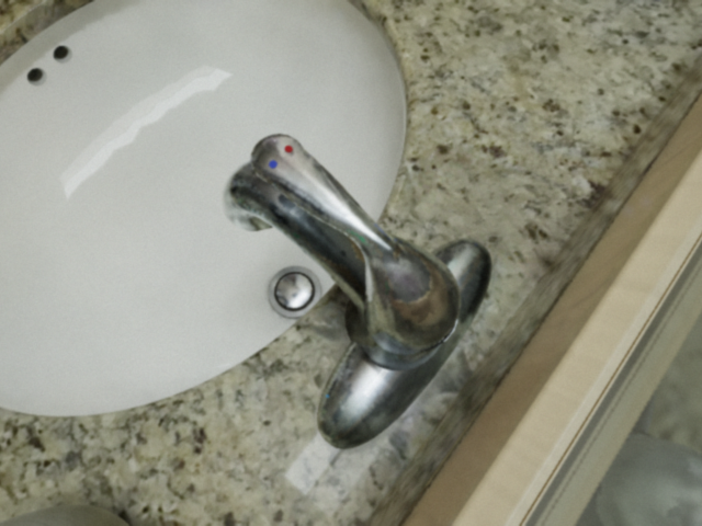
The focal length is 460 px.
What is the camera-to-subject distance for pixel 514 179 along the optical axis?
0.338 metres

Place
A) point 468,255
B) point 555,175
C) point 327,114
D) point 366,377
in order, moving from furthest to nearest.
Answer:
point 327,114 → point 555,175 → point 468,255 → point 366,377

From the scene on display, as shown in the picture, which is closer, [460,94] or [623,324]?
[623,324]

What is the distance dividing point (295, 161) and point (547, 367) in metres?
0.129

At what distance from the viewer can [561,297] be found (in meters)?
0.226

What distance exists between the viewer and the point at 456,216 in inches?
12.89

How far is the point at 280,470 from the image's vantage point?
27.2 cm

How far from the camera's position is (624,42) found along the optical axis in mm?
379

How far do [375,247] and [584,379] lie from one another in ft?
0.296

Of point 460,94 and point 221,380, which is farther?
point 460,94

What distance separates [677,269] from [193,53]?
0.473m

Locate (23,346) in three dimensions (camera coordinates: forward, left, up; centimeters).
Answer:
(38.3, 27.7, -7.1)

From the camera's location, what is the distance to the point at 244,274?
18.46 inches

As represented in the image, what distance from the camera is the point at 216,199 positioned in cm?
48.3

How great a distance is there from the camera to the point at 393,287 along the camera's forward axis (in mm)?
201

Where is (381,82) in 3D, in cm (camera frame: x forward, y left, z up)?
(44.7, -2.9, 17.3)

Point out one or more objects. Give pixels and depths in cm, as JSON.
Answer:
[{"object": "faucet", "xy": [421, 298], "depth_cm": 20.2}]

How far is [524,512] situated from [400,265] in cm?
9.9
